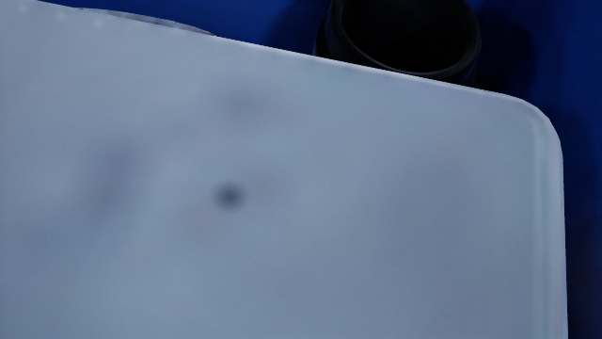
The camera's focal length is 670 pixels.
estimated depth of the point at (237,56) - 120 mm
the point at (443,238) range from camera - 103 mm
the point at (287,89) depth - 116 mm
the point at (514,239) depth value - 104 mm
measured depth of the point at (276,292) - 96 mm
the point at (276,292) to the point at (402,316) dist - 18 mm
